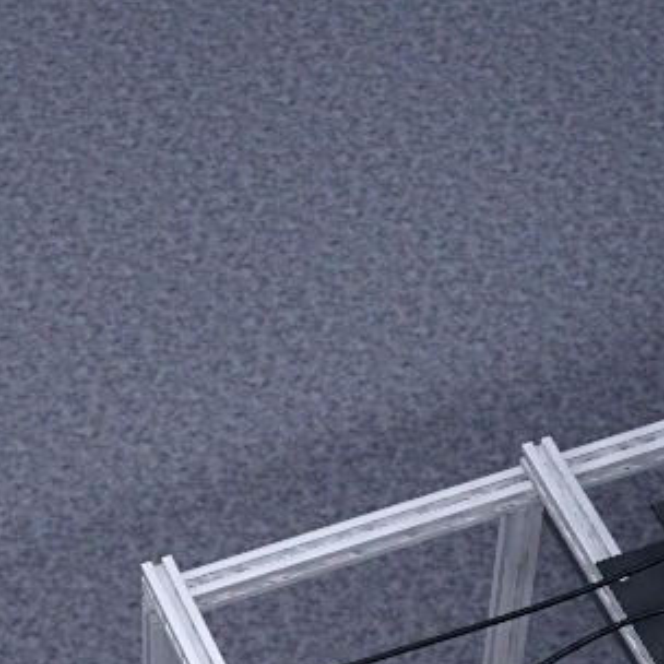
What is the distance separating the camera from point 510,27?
10.308 ft

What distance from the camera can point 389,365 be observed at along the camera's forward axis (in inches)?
111.77

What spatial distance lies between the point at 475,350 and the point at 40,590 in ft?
1.52

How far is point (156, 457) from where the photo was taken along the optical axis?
2759 millimetres

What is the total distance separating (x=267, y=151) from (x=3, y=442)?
427 mm

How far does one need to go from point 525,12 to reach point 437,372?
487mm

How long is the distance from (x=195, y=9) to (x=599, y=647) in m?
0.84

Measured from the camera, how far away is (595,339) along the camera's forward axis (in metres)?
2.87

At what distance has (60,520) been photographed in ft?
8.89

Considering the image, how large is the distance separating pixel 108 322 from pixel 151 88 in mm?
304

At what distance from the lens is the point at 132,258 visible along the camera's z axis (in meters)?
2.92

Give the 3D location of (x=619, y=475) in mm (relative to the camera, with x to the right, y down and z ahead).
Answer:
(184, 91, 2038)

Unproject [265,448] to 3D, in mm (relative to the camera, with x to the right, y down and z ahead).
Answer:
(-58, 101, 2770)

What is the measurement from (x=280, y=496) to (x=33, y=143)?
48.3 centimetres

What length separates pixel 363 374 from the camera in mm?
2831

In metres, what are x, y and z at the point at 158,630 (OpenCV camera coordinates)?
(-0.106, 0.182, 1.952)

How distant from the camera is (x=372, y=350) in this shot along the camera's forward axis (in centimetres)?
285.0

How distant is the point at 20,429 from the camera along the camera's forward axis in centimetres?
277.5
